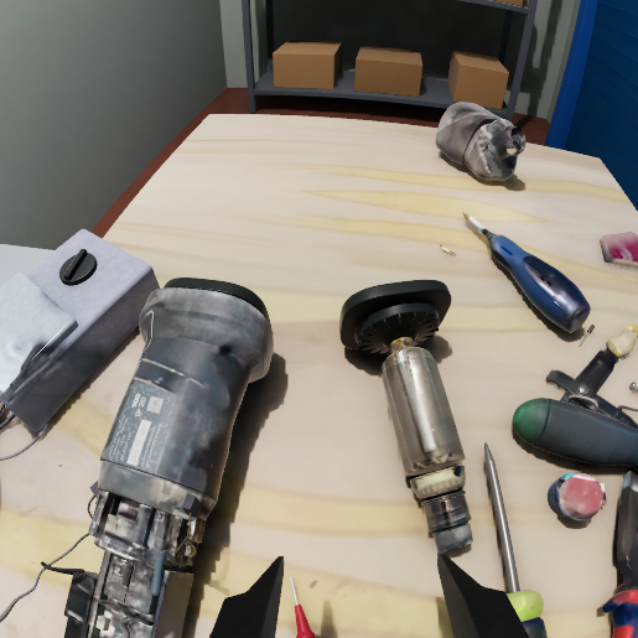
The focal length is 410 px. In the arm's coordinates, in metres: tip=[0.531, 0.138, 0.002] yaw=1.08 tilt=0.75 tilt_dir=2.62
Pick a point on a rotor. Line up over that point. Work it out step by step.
Rotor: at (416, 304)
Where the gripper would land: (350, 572)
Offset right in the image ~ 0.039 m
Offset up in the image ~ 0.143 m
Image right, in the arm's axes = (cos(yaw), sin(yaw)) = (cos(1.08), sin(1.08)) = (0.471, 0.882)
Image up, in the arm's axes = (-sin(yaw), cos(yaw)) = (-0.882, 0.471)
Move = offset right * image right + offset up * image up = 0.039 * (0.471, 0.882) + 0.143 * (-0.882, 0.471) = (-0.108, 0.102) m
Target = tip + move = (0.531, 0.138) + (-0.108, 0.102) = (0.423, 0.240) m
Length of the move = sqrt((-0.108)**2 + 0.102**2) = 0.149 m
Lined up before moving (within 0.02 m)? 0.149 >= 0.02, so no
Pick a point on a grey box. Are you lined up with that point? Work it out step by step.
Grey box: at (25, 356)
Where the gripper would land: (350, 572)
Offset right in the image ~ -0.214 m
Offset up in the image ~ 0.097 m
Image right, in the arm's axes = (cos(yaw), sin(yaw)) = (cos(1.08), sin(1.08)) = (0.471, 0.882)
Image up, in the arm's axes = (-sin(yaw), cos(yaw)) = (-0.882, 0.471)
Move = offset right * image right + offset up * image up = -0.214 * (0.471, 0.882) + 0.097 * (-0.882, 0.471) = (-0.186, -0.143) m
Target = tip + move = (0.531, 0.138) + (-0.186, -0.143) = (0.345, -0.005) m
Length of the move = sqrt((-0.186)**2 + (-0.143)**2) = 0.235 m
Lined up (within 0.02 m)? 0.235 >= 0.02, so no
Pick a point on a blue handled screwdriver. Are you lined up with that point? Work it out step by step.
Blue handled screwdriver: at (527, 269)
Where the gripper would land: (350, 572)
Offset right in the image ~ 0.146 m
Offset up in the image ~ 0.208 m
Image right, in the arm's axes = (cos(yaw), sin(yaw)) = (cos(1.08), sin(1.08)) = (0.471, 0.882)
Image up, in the arm's axes = (-sin(yaw), cos(yaw)) = (-0.882, 0.471)
Move = offset right * image right + offset up * image up = 0.146 * (0.471, 0.882) + 0.208 * (-0.882, 0.471) = (-0.115, 0.227) m
Target = tip + move = (0.531, 0.138) + (-0.115, 0.227) = (0.416, 0.365) m
Length of the move = sqrt((-0.115)**2 + 0.227**2) = 0.254 m
Lined up (within 0.02 m)? 0.254 >= 0.02, so no
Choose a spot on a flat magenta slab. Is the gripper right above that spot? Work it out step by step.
Flat magenta slab: at (627, 242)
Where the gripper would land: (350, 572)
Offset right in the image ~ 0.307 m
Offset up in the image ~ 0.272 m
Image right, in the arm's axes = (cos(yaw), sin(yaw)) = (cos(1.08), sin(1.08)) = (0.471, 0.882)
Image up, in the arm's axes = (-sin(yaw), cos(yaw)) = (-0.882, 0.471)
Move = offset right * image right + offset up * image up = 0.307 * (0.471, 0.882) + 0.272 * (-0.882, 0.471) = (-0.095, 0.399) m
Target = tip + move = (0.531, 0.138) + (-0.095, 0.399) = (0.436, 0.537) m
Length of the move = sqrt((-0.095)**2 + 0.399**2) = 0.410 m
Lined up (within 0.02 m)? 0.410 >= 0.02, so no
